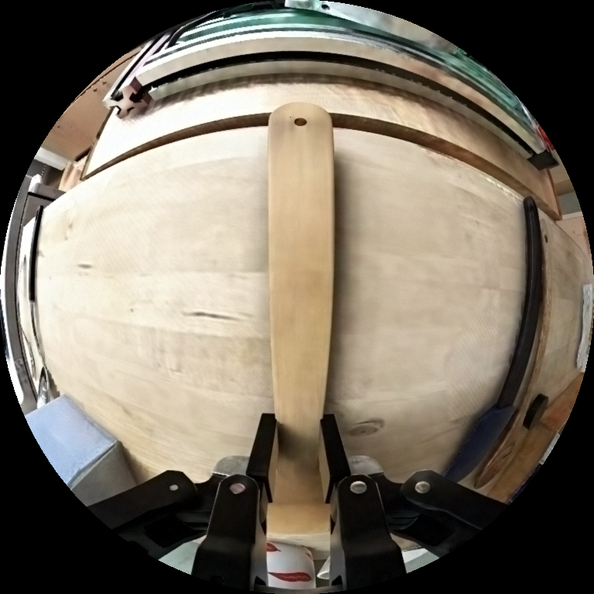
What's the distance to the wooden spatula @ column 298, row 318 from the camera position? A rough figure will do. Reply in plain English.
Around 7 centimetres.
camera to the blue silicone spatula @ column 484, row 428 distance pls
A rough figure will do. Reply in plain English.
9 centimetres.
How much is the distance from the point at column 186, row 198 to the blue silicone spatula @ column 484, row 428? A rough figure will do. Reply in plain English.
Somewhere around 28 centimetres.
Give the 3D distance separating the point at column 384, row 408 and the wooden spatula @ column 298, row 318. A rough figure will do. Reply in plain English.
Looks like 8 centimetres.
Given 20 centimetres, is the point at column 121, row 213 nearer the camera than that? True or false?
true
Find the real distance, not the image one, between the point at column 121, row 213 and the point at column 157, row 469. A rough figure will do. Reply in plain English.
Straight line: 22 centimetres.
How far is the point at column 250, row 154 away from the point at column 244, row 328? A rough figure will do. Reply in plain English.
10 centimetres or so.
